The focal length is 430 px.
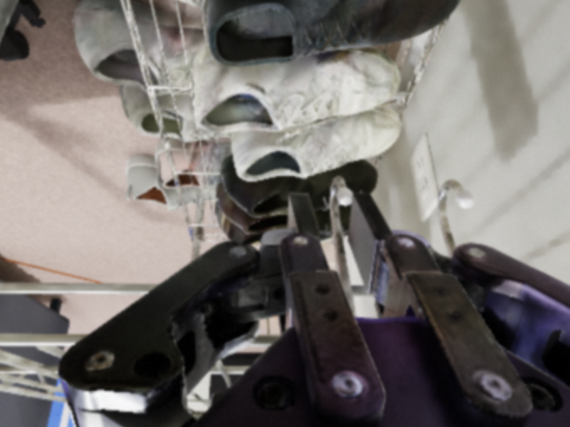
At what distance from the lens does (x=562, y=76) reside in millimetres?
368

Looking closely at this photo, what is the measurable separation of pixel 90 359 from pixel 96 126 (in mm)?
980

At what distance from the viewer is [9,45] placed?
0.669 m

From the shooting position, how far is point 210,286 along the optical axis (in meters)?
0.105

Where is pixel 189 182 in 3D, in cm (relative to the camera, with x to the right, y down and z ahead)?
(-23.2, -7.6, 103.9)

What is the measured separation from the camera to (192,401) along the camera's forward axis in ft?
1.473

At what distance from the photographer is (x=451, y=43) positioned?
0.586 m

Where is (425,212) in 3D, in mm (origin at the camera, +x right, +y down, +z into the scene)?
(215, -1, 669)

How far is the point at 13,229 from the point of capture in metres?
1.426

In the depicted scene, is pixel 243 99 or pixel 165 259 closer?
pixel 243 99

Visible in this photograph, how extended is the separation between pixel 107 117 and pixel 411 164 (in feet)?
2.104

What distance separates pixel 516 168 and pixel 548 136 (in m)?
0.054

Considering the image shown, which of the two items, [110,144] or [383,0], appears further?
[110,144]

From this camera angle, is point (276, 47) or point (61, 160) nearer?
point (276, 47)

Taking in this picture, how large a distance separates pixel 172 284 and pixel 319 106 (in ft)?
1.620

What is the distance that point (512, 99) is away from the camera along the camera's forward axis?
442 mm

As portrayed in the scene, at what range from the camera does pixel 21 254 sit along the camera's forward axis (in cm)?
162.5

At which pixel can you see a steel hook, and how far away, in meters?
(340, 194), 0.164 meters
